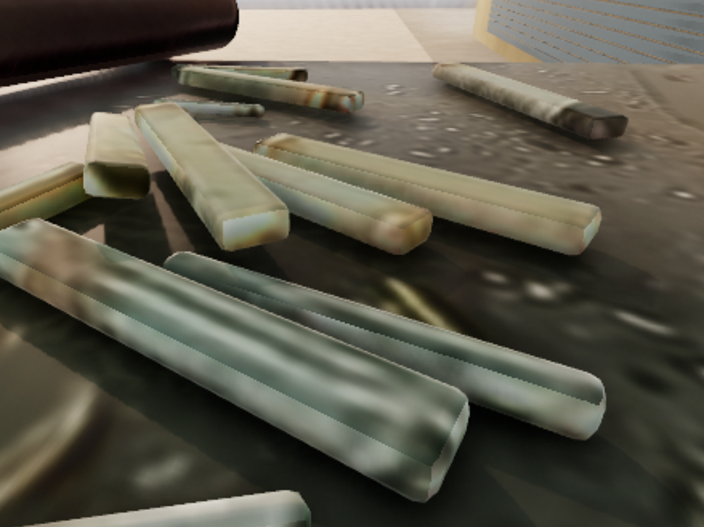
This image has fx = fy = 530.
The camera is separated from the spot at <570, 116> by 0.11 meters.
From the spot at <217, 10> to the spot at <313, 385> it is 0.19 meters.
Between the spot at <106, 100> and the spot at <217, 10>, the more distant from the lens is the spot at <217, 10>.
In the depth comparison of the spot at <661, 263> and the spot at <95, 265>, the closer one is the spot at <95, 265>.
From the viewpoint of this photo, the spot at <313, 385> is 0.04 meters away.
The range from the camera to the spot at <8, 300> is 0.05 meters.
